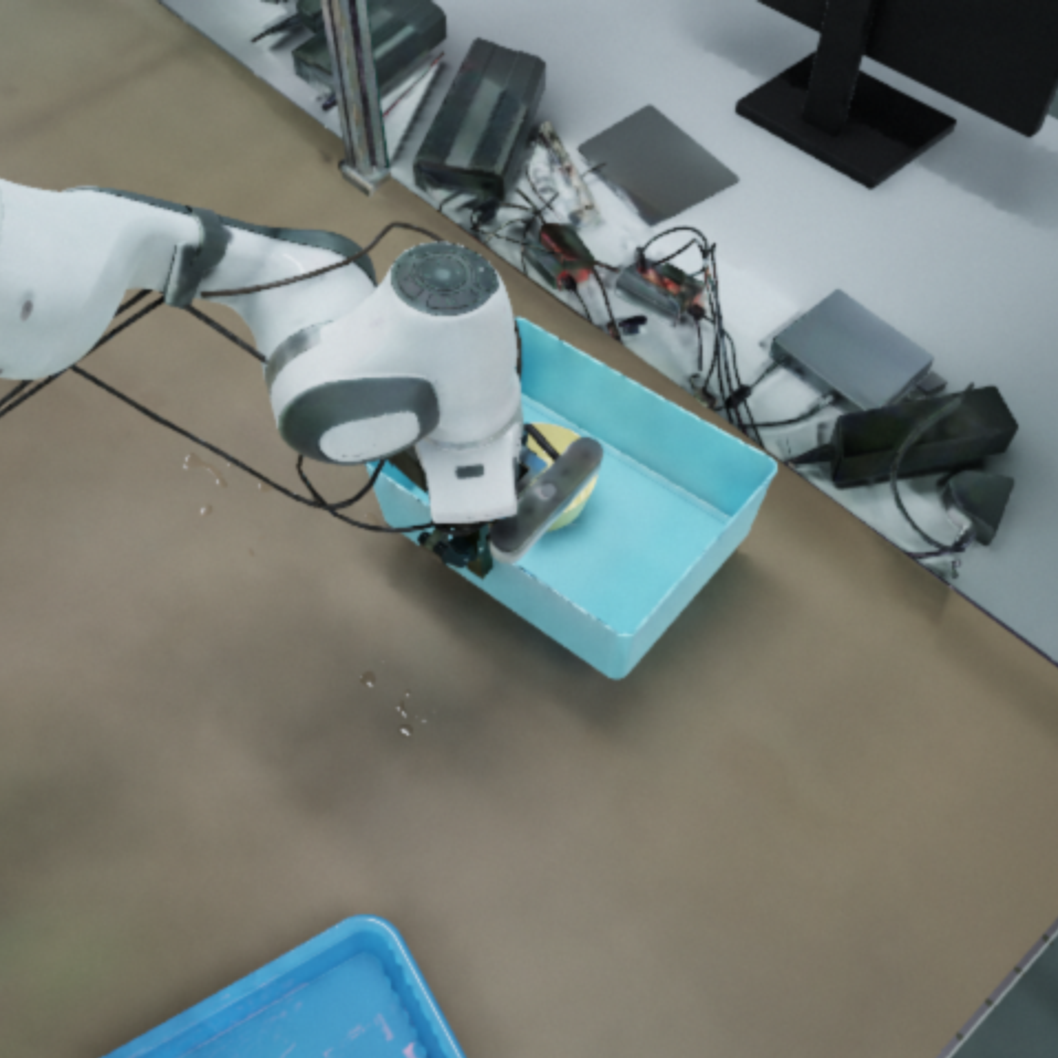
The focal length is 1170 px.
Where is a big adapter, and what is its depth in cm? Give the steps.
Position in the image: (877, 447)
Endpoints: (835, 448), (1013, 416)
Span in the image = sqrt((1013 - 835)**2 + (448 - 416)**2) = 181 px
Physical span ~ 19.9 cm
Distance from the camera = focal length * physical span / span in the image = 1170 * 19.9 / 181 = 128.6 cm
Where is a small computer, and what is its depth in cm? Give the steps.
Position in the image: (822, 352)
Endpoints: (798, 318), (903, 396)
Span in the image = sqrt((903 - 798)**2 + (396 - 318)**2) = 131 px
Physical span ~ 15.2 cm
Distance from the camera = focal length * physical span / span in the image = 1170 * 15.2 / 131 = 135.8 cm
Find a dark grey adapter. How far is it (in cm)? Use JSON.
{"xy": [970, 506], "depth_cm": 121.3}
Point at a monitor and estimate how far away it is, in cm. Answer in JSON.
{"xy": [990, 40], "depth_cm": 135.1}
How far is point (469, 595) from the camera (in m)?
1.206
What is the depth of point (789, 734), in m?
1.097
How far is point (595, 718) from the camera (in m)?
1.118
